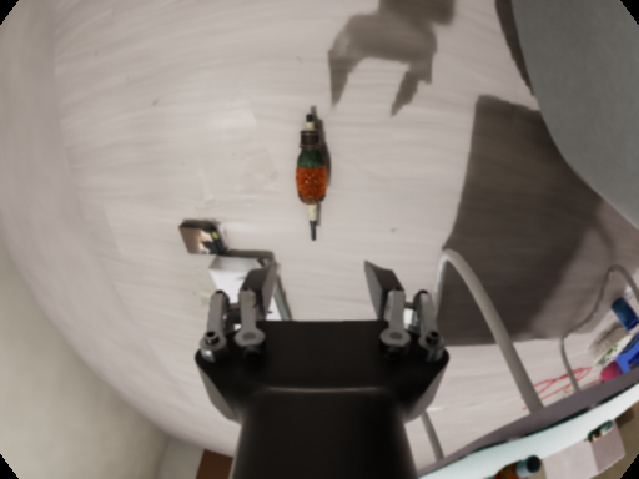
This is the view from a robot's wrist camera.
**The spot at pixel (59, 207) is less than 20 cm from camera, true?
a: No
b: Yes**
a

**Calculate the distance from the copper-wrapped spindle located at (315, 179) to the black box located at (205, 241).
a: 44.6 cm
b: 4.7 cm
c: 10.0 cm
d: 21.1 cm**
d

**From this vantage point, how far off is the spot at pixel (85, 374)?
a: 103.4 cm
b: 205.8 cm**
a

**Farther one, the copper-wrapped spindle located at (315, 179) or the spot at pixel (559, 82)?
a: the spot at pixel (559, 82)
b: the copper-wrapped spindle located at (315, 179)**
b

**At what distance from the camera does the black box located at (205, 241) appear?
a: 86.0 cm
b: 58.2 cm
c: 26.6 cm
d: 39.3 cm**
d

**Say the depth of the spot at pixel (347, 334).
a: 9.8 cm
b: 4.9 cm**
a

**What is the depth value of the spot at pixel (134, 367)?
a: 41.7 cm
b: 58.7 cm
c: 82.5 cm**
c

